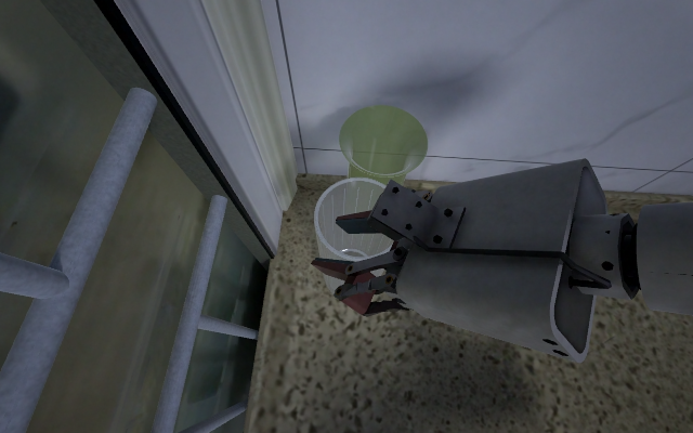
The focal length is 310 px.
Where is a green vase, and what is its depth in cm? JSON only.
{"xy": [365, 146], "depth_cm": 41.2}
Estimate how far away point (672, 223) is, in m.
0.102
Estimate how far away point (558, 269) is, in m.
0.118
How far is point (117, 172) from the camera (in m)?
0.176
